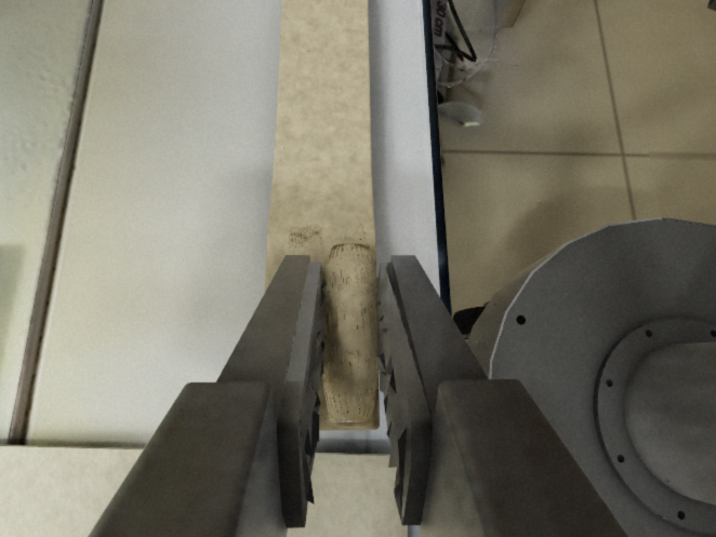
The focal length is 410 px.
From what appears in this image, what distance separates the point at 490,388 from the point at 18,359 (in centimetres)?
12.7

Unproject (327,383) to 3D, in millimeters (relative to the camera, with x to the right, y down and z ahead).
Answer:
(-5, 19, 67)

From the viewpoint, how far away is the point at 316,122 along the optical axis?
104 millimetres

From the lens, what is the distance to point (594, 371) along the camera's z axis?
1.677 feet

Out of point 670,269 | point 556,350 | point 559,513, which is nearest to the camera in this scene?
point 559,513

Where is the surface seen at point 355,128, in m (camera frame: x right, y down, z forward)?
(-0.001, -0.036, 0.104)

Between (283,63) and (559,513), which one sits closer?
(559,513)

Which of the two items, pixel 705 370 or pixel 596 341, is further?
pixel 596 341

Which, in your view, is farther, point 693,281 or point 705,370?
point 693,281

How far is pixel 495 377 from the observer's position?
50.5 cm

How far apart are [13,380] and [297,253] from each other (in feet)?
0.284

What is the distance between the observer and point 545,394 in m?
0.501

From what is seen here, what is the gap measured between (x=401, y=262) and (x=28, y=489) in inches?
4.03

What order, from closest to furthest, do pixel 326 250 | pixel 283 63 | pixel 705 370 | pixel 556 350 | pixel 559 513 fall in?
pixel 559 513, pixel 326 250, pixel 283 63, pixel 705 370, pixel 556 350

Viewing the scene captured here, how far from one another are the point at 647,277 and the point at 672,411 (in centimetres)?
19.7

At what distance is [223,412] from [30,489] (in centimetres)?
10.0

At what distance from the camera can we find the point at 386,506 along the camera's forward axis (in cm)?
9.6

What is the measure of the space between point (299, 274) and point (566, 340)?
0.542 meters

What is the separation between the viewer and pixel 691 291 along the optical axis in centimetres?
54.4

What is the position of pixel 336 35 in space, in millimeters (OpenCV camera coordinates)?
(-6, -63, 112)

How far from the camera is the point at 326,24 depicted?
0.113m

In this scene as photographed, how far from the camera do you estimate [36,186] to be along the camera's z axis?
122 mm

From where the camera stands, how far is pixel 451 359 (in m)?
0.045
